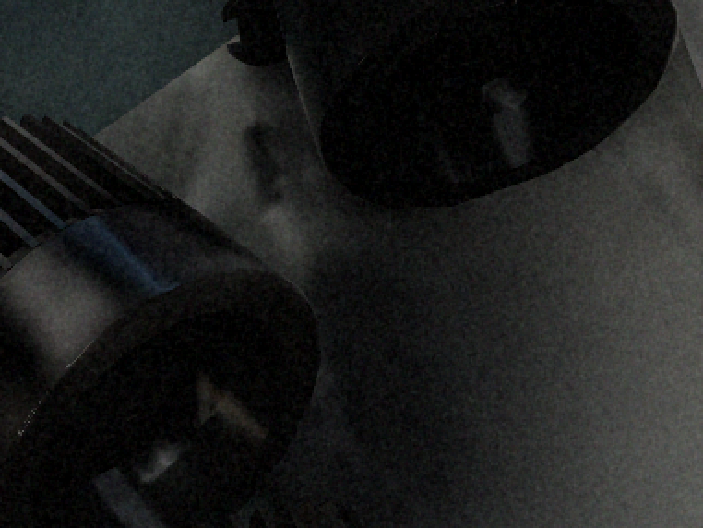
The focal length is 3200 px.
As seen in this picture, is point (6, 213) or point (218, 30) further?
point (218, 30)

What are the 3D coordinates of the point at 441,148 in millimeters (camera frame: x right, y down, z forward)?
(15, -19, 522)

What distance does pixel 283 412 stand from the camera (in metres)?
0.492

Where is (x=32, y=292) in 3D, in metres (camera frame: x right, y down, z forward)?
(-0.046, 0.004, 0.459)

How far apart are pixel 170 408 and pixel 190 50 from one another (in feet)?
0.260

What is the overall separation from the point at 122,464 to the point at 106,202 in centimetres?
4.9

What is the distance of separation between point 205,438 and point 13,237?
51 millimetres

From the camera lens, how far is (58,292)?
457 mm

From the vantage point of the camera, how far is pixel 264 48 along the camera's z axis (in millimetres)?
539

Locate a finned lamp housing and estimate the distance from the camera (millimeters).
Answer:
(425, 47), 508 millimeters

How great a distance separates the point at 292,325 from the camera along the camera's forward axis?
1.573ft

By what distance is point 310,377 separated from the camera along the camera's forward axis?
491 mm

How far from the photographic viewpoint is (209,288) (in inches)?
18.13

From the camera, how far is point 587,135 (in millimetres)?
521

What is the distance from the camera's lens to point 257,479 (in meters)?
0.498

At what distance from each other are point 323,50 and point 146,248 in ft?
0.157
